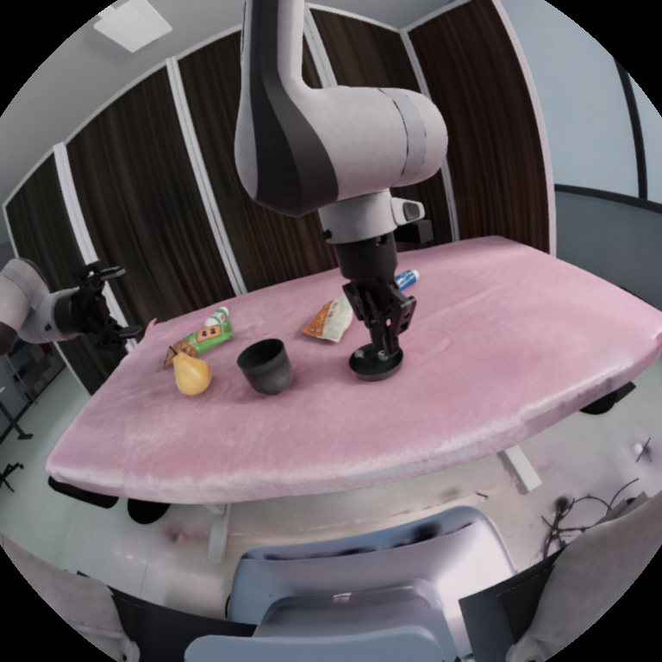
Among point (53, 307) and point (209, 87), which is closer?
point (53, 307)

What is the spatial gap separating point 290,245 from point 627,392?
1.718m

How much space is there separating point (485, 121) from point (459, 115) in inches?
5.14

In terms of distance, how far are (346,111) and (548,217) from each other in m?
1.012

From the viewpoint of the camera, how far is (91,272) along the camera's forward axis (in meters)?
0.859

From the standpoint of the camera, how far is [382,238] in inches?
11.49

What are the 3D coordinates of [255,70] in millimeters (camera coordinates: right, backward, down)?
(-46, -106, -158)

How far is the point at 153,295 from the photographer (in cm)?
95.9

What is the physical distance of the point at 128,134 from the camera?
638 mm

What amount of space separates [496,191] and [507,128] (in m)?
0.275

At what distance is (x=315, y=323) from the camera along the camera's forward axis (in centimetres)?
53.2

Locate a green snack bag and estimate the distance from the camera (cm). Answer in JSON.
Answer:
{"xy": [202, 337], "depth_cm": 60.5}

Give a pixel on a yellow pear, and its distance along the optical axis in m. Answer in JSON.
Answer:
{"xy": [197, 380], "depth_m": 0.438}

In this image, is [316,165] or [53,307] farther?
[53,307]

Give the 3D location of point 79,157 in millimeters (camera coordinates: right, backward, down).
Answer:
(-1092, -634, -755)

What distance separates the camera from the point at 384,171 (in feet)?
0.568

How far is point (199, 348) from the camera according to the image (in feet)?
1.923

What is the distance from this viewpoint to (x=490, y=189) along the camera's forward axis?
86.7 cm

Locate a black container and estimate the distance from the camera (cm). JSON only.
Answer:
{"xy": [273, 379], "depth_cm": 37.1}

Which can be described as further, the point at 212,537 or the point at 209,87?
the point at 212,537
